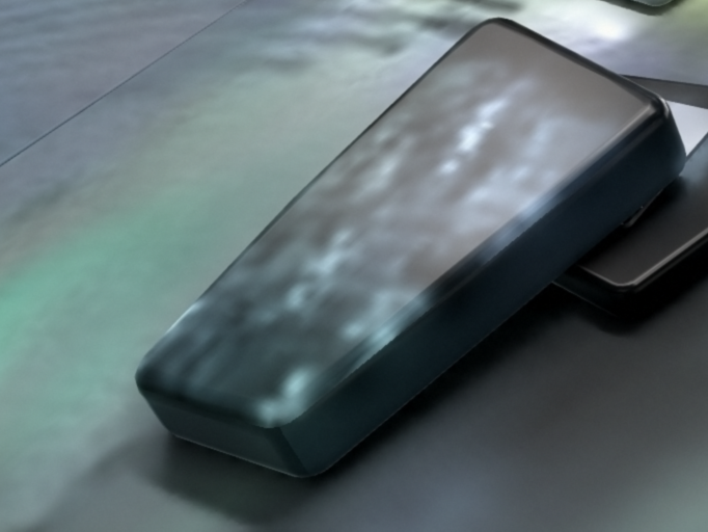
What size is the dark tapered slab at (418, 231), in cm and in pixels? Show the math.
Real span ≈ 19.7 cm
Endpoints: (175, 436), (612, 70)
Apparent span = sqrt((612 - 175)^2 + (436 - 70)^2) = 570 px
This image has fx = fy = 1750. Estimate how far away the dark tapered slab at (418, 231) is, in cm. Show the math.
Depth = focal length * real span / apparent span = 1750 * 19.7 / 570 = 60.5 cm
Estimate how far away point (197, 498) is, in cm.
58.1
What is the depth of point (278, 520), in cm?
56.1
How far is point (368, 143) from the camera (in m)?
0.64
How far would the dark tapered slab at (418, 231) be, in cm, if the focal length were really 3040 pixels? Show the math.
Depth = focal length * real span / apparent span = 3040 * 19.7 / 570 = 105.1 cm
